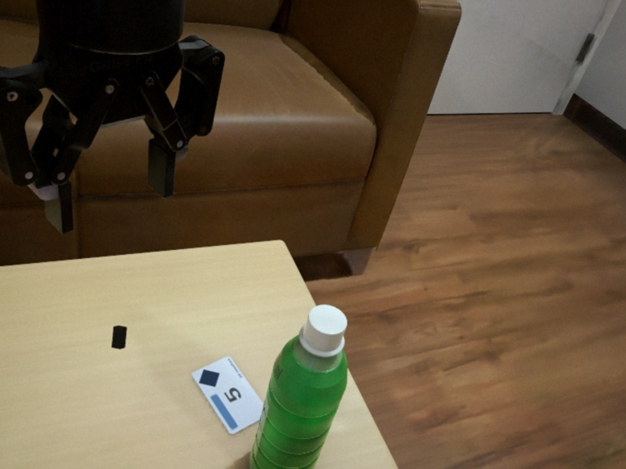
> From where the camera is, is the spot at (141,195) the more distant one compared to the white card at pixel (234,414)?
Yep
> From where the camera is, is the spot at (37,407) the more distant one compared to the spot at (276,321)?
Nope
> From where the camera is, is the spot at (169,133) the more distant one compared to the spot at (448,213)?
Nope
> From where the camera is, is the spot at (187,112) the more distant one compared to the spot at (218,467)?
Nope
